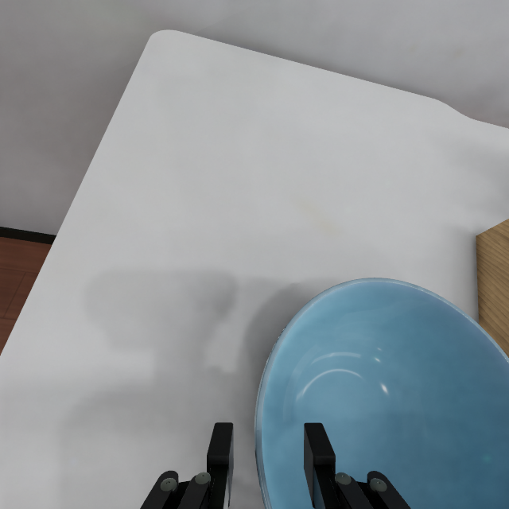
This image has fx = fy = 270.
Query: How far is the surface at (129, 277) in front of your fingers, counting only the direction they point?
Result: 0.098m
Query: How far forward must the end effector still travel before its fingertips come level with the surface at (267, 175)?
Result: 0.171m
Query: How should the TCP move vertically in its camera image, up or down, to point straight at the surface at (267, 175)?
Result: up
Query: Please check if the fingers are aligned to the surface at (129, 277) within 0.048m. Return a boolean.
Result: false
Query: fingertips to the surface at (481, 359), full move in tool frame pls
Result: 0.128m right / 0.014m up / 0.053m forward
